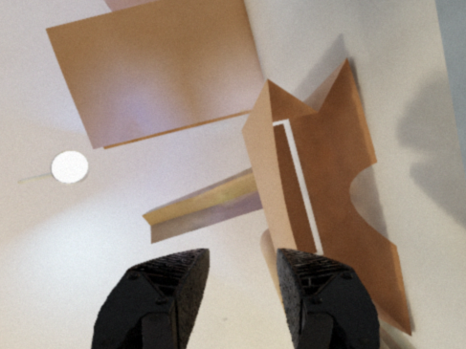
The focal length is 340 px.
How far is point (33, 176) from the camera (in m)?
0.861
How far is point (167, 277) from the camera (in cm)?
13.4
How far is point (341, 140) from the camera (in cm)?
29.8
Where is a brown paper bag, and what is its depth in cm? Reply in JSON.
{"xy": [218, 68], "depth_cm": 59.8}
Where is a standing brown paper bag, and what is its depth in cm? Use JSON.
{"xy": [338, 160], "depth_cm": 32.4}
